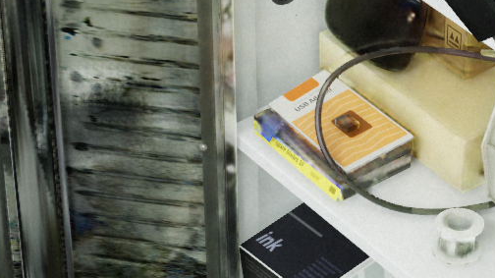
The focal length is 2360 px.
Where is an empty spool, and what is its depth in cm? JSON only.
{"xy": [459, 228], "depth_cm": 213.1}
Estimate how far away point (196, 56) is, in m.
2.198
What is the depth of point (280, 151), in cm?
224.9
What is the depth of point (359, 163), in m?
2.184
